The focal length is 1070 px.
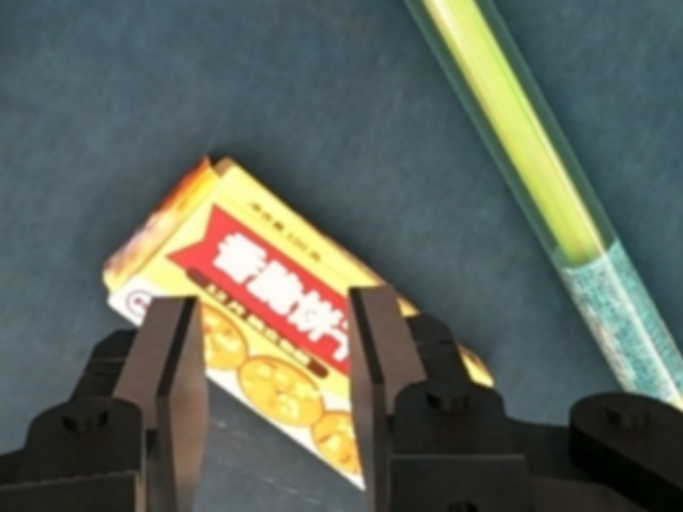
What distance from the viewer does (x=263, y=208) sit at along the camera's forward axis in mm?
416

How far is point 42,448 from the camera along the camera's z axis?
0.365 feet

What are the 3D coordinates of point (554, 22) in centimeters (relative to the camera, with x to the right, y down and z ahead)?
(8.6, -9.4, 42.5)

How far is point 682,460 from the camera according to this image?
105mm

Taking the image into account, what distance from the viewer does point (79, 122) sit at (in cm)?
41.7

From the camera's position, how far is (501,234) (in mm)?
458

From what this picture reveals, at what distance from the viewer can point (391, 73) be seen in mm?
425

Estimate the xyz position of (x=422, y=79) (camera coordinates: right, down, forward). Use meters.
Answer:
(0.033, -0.071, 0.428)

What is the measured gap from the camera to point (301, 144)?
43.2cm

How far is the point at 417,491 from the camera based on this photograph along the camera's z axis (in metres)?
0.09

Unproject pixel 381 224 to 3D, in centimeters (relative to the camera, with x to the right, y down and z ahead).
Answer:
(1.7, -1.3, 44.9)

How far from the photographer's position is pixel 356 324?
145mm

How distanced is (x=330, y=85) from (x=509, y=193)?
3.56 inches
